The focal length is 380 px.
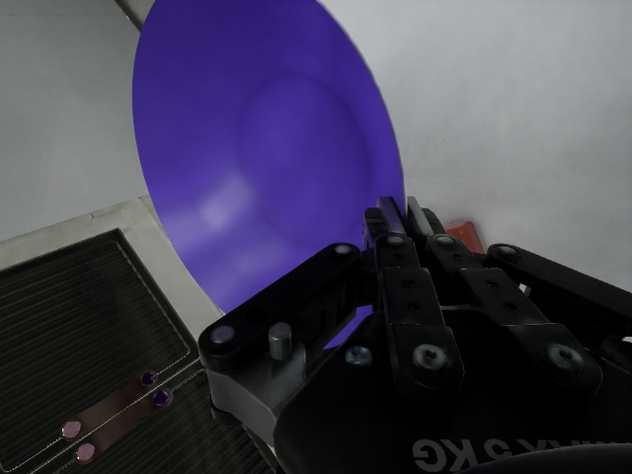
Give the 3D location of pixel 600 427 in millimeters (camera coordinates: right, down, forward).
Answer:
(52, 35, 69)

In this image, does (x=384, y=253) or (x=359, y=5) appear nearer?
(x=384, y=253)

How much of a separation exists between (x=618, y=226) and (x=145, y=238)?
1.780 ft

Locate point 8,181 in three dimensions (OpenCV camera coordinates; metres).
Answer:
(-0.605, -0.110, 0.742)

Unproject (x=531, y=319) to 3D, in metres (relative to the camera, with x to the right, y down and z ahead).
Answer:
(0.049, 0.019, 0.085)

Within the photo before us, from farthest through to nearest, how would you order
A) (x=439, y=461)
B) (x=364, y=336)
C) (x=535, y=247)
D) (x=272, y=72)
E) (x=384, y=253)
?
1. (x=535, y=247)
2. (x=272, y=72)
3. (x=384, y=253)
4. (x=364, y=336)
5. (x=439, y=461)

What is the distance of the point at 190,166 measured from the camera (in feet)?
0.88

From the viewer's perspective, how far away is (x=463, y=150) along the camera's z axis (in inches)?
18.38

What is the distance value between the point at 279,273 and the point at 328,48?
146mm

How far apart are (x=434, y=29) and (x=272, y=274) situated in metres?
0.36

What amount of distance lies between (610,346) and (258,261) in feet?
0.69

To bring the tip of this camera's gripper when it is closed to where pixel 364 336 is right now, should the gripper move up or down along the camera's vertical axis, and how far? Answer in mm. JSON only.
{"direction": "down", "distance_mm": 31}

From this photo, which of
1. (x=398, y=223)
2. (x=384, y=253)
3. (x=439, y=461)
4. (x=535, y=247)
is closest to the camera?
(x=439, y=461)

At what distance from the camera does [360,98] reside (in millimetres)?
165

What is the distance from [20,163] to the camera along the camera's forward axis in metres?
0.77

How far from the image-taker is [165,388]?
0.41m

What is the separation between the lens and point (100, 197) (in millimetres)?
810

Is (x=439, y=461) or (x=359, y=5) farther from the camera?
(x=359, y=5)

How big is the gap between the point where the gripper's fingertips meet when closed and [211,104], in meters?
0.15

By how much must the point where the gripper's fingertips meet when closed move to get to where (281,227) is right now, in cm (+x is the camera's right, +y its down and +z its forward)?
(-5.8, 0.2, 9.8)

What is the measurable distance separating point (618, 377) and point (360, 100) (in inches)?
5.23

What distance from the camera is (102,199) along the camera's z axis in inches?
31.84

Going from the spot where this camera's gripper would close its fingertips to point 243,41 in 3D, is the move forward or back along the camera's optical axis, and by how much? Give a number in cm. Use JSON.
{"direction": "forward", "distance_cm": 3.4}

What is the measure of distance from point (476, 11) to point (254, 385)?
1.504 ft

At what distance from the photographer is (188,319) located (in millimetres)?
457

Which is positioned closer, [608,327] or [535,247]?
[608,327]

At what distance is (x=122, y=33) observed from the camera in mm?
1102
